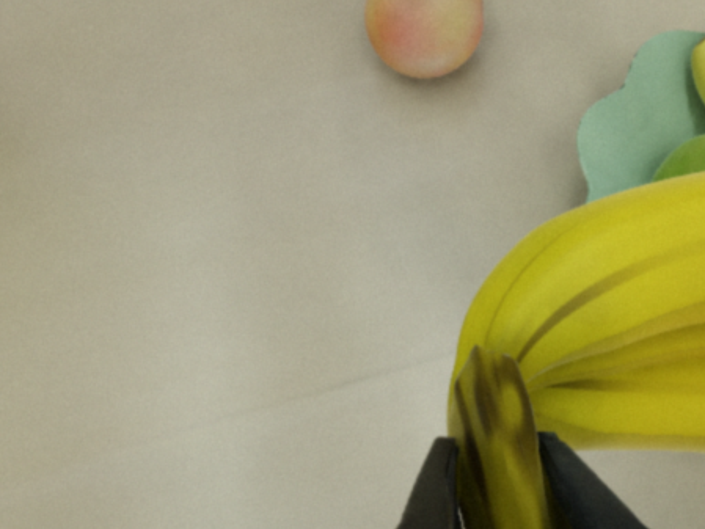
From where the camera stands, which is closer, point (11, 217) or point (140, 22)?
point (11, 217)

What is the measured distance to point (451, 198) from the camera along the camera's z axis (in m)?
0.40

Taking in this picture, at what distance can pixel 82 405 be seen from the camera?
38.8 centimetres

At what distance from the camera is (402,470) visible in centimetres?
34.8

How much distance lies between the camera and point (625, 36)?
16.38 inches

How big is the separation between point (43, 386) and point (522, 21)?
38.3 cm

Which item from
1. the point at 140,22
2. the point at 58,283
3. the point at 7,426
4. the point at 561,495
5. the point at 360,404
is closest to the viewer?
the point at 561,495

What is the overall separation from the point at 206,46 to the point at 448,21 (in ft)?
0.61

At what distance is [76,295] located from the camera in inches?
16.18

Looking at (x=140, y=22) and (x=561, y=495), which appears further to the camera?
(x=140, y=22)

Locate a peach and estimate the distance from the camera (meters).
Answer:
(448, 25), 0.367 meters

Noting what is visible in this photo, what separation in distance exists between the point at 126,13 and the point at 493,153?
11.39 inches

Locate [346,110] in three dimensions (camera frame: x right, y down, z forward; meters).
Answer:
(-0.003, -0.104, 0.428)

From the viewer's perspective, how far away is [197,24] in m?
0.47

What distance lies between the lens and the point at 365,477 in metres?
0.35

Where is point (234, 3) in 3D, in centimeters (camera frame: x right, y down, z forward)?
(-8.4, -19.1, 47.1)

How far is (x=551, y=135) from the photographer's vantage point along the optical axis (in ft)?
1.31

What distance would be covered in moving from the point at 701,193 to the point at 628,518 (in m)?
0.08
